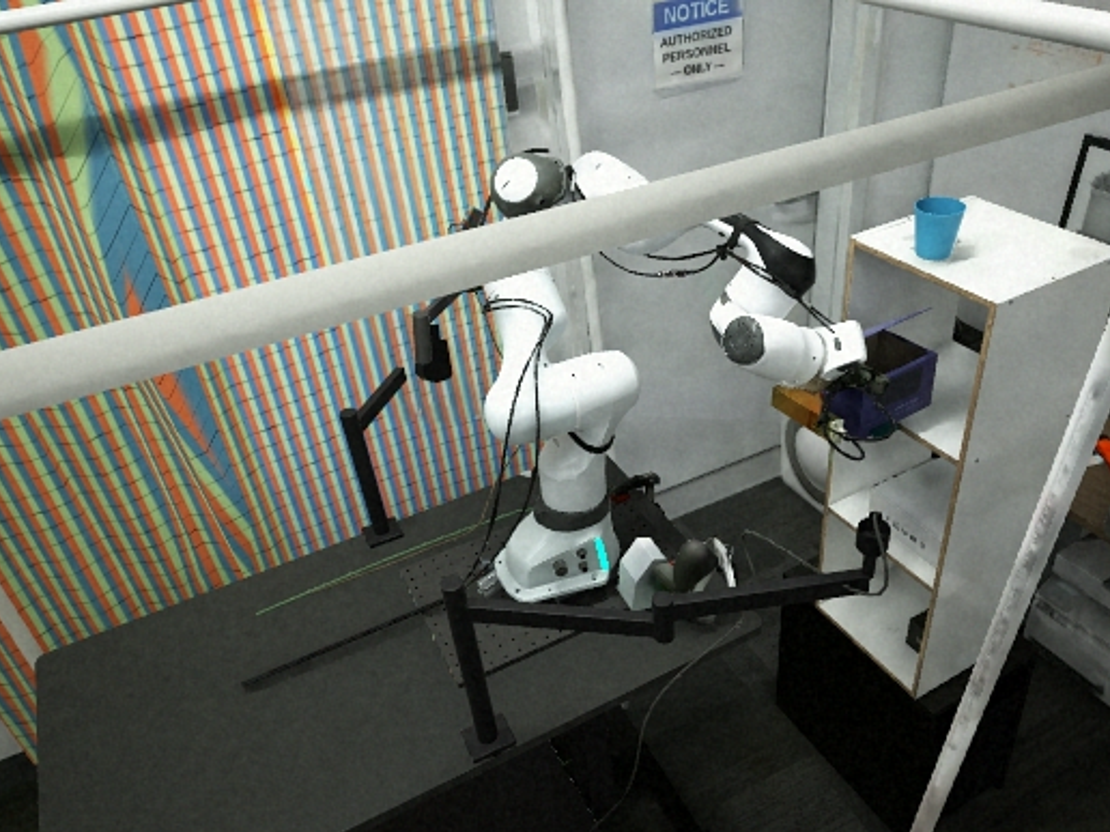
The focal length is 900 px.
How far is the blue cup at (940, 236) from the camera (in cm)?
150.5
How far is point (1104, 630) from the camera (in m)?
2.323
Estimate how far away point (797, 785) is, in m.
2.246
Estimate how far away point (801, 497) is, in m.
3.134
